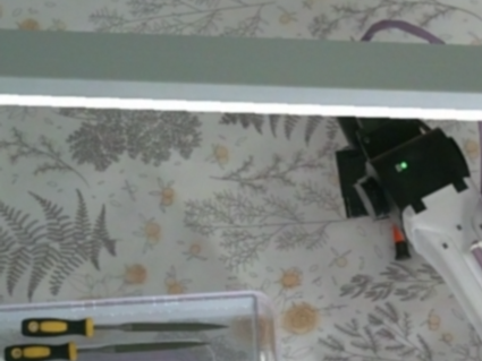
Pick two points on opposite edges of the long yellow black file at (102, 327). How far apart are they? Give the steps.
Physical span ≈ 17.5 cm
Edges: (21, 327), (227, 327)
Span in pixels = 227 - 21 = 206 px
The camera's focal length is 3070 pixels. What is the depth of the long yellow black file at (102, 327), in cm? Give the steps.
Distance from the camera = focal length * physical span / span in pixels = 3070 * 17.5 / 206 = 260.8 cm
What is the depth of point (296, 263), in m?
2.759
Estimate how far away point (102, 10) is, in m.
2.807
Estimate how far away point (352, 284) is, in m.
2.757
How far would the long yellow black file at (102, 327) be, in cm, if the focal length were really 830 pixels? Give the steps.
Distance from the camera = focal length * physical span / span in pixels = 830 * 17.5 / 206 = 70.5 cm
